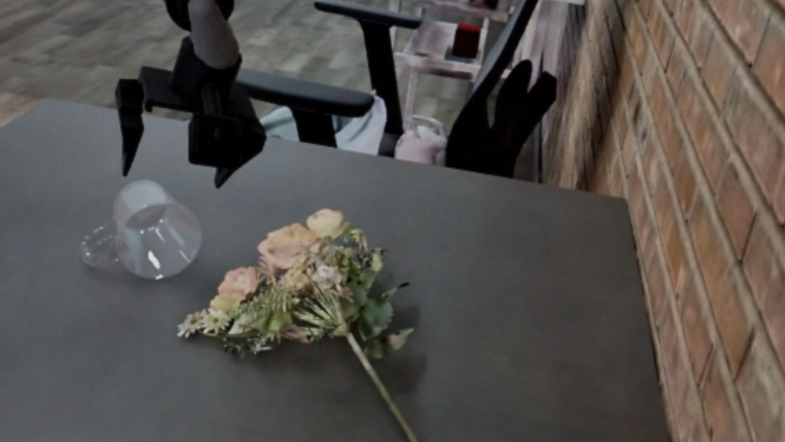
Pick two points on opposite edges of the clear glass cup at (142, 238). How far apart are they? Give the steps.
True span: about 8.8 cm
Opposite edges: (114, 217), (184, 268)
Span in the image = sqrt((184 - 114)^2 + (268 - 217)^2) = 87 px
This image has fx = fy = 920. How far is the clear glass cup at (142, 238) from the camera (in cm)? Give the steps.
Depth = focal length * true span / span in the image = 920 * 8.8 / 87 = 93.1 cm
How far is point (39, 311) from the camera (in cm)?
83.8
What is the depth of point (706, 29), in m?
0.96
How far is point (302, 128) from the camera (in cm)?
155.9
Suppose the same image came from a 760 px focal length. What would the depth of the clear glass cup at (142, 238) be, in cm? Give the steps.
Depth = focal length * true span / span in the image = 760 * 8.8 / 87 = 76.9 cm
